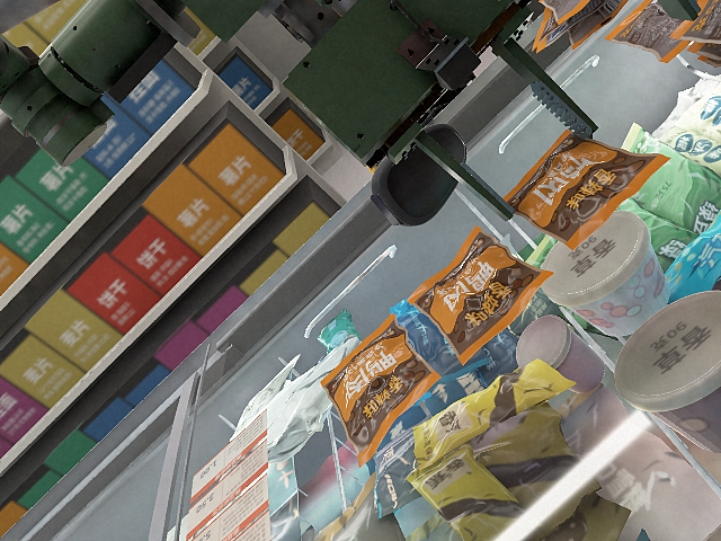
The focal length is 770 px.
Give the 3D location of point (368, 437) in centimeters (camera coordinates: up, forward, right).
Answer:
(-10.3, 47.4, 0.5)

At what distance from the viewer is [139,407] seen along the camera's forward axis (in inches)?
36.35

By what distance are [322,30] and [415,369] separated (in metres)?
0.81

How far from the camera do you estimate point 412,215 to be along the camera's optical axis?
611mm

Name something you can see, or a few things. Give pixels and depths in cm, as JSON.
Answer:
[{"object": "snack packet", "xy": [577, 203], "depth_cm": 44.0}]

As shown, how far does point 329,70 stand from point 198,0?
51.7cm

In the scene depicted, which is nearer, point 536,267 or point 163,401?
point 536,267

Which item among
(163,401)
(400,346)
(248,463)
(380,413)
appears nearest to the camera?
(380,413)

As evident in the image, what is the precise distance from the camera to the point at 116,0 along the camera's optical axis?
3.107ft

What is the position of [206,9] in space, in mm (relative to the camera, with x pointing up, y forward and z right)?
(314, 931, -185)

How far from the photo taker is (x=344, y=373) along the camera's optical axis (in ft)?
1.76

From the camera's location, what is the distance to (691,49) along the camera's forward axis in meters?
0.49

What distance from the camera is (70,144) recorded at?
0.99 metres

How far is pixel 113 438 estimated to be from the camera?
933 mm

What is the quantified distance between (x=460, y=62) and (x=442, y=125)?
7.33 inches

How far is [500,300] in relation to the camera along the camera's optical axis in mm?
461

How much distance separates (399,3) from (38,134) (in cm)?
68.9

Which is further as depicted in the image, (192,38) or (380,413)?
(192,38)
